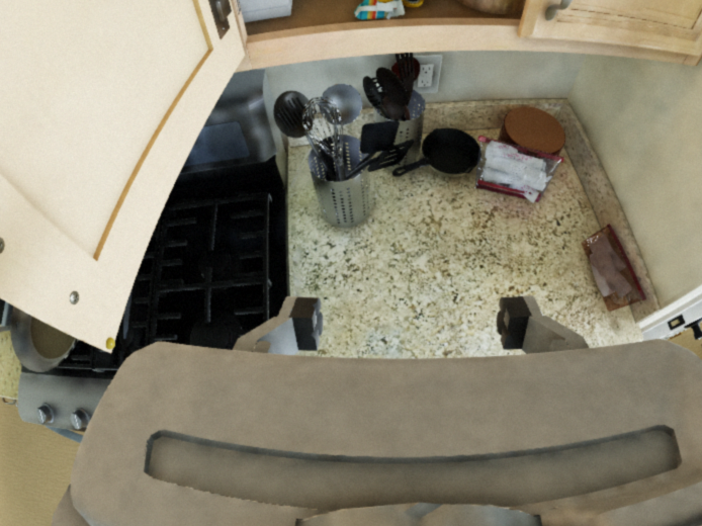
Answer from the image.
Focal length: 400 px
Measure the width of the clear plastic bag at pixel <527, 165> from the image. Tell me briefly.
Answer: The clear plastic bag at pixel <527, 165>: about 4.8 in.
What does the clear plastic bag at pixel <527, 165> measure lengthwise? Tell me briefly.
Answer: Around 7.1 in, longest side.
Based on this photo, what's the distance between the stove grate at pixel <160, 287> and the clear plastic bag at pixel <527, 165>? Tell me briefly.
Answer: 34.0 in or so.
